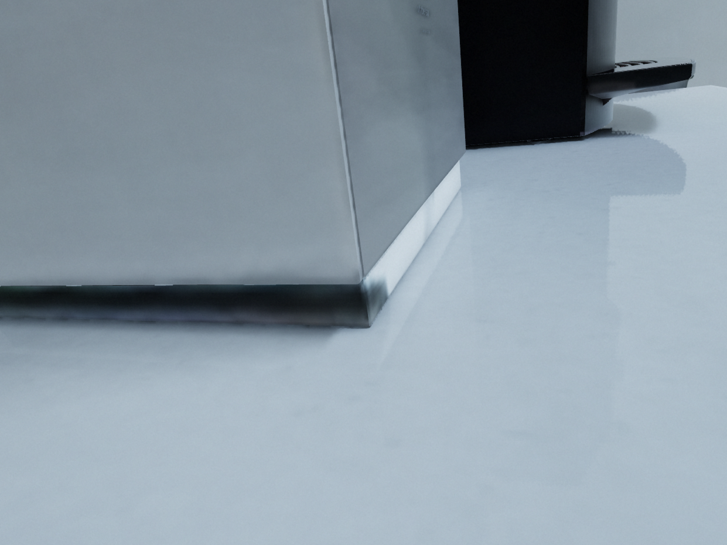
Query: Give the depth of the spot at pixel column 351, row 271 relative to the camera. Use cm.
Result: about 12.0 centimeters
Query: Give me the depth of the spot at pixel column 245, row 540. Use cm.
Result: about 7.4 centimeters
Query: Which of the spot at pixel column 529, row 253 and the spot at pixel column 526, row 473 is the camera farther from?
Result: the spot at pixel column 529, row 253
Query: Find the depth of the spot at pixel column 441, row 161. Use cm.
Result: about 21.0 centimeters
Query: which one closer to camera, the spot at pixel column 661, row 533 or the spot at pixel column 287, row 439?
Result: the spot at pixel column 661, row 533
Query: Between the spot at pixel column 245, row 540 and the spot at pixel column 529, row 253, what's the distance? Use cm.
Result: about 12.6 centimeters
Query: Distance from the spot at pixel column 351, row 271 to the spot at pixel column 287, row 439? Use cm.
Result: about 4.2 centimeters
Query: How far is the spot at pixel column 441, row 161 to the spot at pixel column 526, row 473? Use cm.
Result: about 15.1 centimeters
